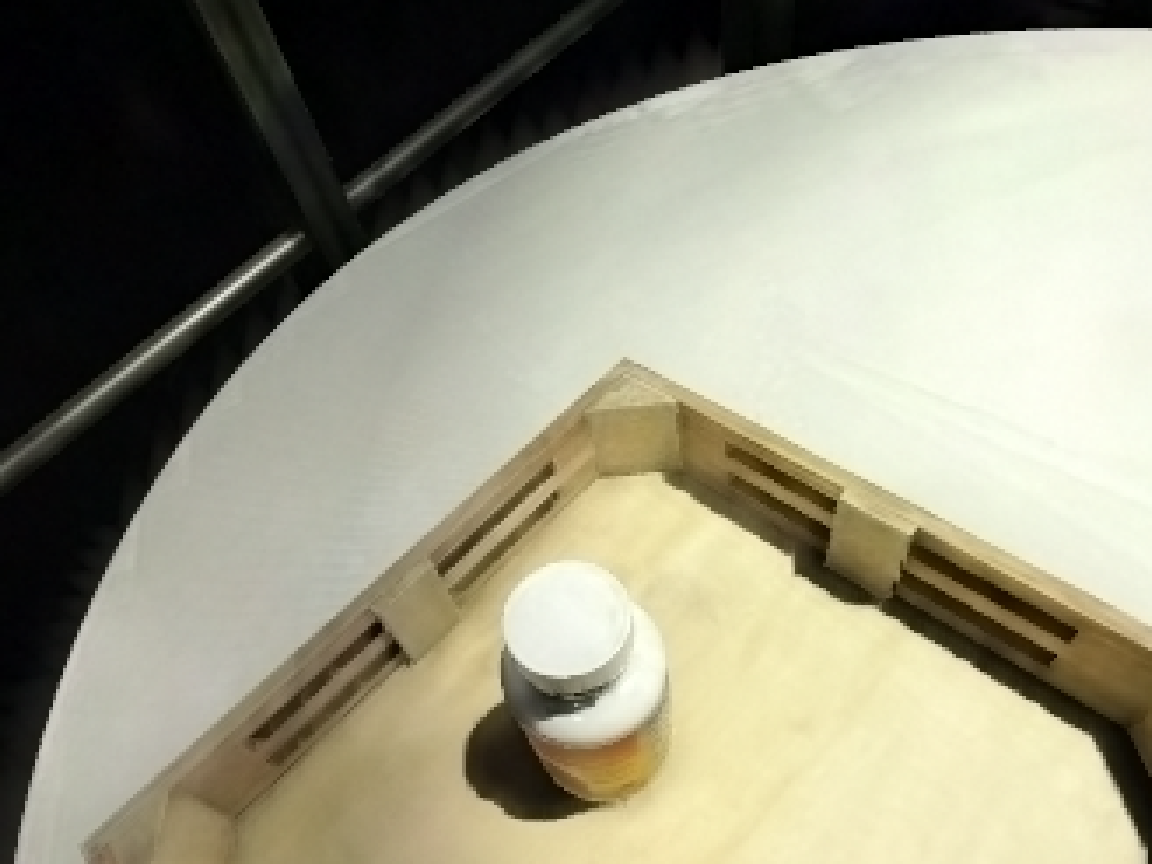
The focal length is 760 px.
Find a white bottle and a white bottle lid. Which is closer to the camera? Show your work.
White bottle: at (597, 757), depth ≈ 25.0 cm
White bottle lid: at (568, 638), depth ≈ 22.4 cm
Comparison: 22.4 < 25.0
Closer: white bottle lid
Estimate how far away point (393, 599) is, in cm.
31.0
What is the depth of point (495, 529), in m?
0.345
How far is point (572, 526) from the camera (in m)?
0.373
